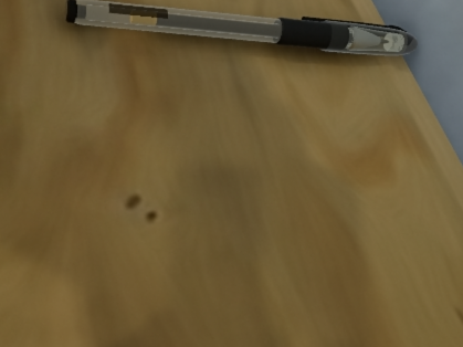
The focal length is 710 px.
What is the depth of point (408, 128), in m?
0.278
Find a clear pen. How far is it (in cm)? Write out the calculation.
Pixel: (306, 37)
Endpoints: (65, 11), (331, 36)
Size in pixels = √((331 − 65)² + (36 − 11)²) = 267 px
Actual size ≈ 10.6 cm
Distance from the camera = focal length × actual size / size in pixels = 710 × 10.6 / 267 = 28.2 cm
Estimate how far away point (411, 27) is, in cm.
30.6
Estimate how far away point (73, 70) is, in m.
0.249
